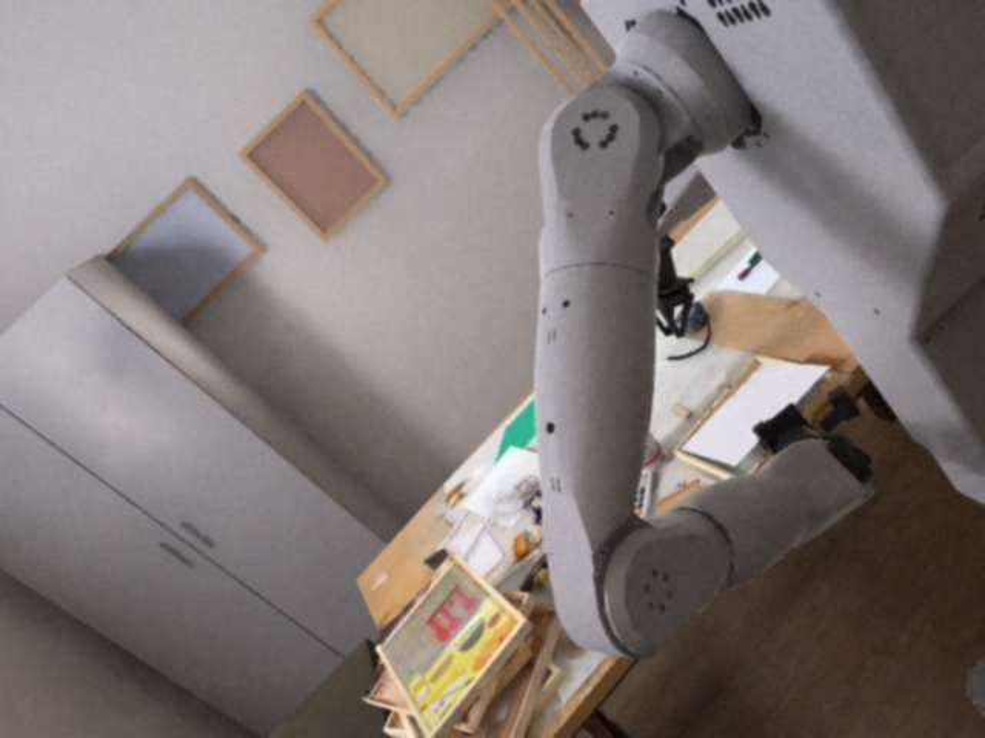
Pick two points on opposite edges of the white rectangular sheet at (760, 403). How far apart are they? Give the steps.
Real size: about 22.2 cm
Endpoints: (708, 458), (798, 364)
Size in the image = sqrt((798 - 708)^2 + (458 - 364)^2) = 130 px
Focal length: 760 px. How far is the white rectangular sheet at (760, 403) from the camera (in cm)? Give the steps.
Distance = focal length * real size / size in the image = 760 * 22.2 / 130 = 129.8 cm
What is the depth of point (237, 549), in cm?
270.7
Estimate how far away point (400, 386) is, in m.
3.174
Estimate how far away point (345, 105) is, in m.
2.817
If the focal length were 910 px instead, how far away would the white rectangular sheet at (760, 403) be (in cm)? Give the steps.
Distance = focal length * real size / size in the image = 910 * 22.2 / 130 = 155.4 cm
